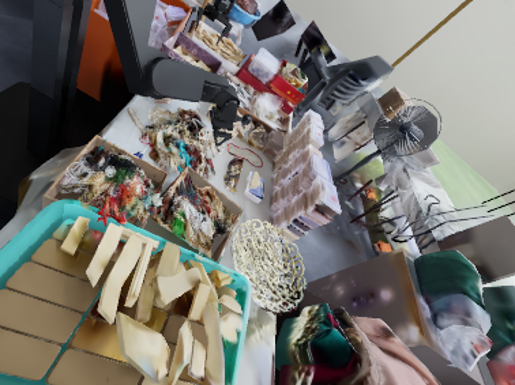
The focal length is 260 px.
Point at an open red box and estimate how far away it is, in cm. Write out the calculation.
Position in the image: (301, 93)
Endpoints: (277, 72), (303, 98)
Apparent size = sqrt((303 - 277)^2 + (98 - 72)^2) = 37 px
Actual size ≈ 19.2 cm
Distance from the camera = focal length * actual size / apparent size = 260 * 19.2 / 37 = 134.9 cm
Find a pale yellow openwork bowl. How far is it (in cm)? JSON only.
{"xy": [244, 255], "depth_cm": 80.4}
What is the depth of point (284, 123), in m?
1.43
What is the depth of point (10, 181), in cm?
101.6
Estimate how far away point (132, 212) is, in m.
0.61
